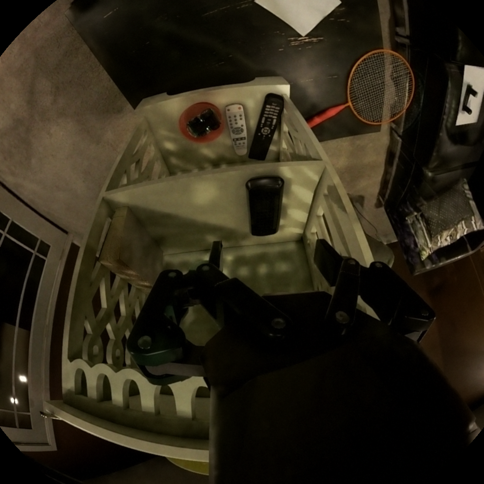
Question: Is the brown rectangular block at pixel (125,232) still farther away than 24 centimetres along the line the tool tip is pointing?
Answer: No.

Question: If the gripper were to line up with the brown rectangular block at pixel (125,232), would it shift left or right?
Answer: Left.

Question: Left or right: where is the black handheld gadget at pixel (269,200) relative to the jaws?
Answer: Right.

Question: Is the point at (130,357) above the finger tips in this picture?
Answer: No.

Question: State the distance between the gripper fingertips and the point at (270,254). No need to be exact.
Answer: 31 centimetres.

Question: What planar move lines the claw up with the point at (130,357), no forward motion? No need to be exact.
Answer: Left: 23 centimetres; down: 25 centimetres.

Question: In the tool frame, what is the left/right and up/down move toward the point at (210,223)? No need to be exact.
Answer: Left: 7 centimetres; down: 6 centimetres.

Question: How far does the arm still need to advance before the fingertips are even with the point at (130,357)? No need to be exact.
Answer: 5 centimetres.

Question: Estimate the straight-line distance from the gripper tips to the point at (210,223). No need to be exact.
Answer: 25 centimetres.

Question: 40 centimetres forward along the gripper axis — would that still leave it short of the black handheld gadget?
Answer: No.

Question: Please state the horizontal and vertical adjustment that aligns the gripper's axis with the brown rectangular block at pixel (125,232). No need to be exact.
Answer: Left: 21 centimetres; down: 4 centimetres.

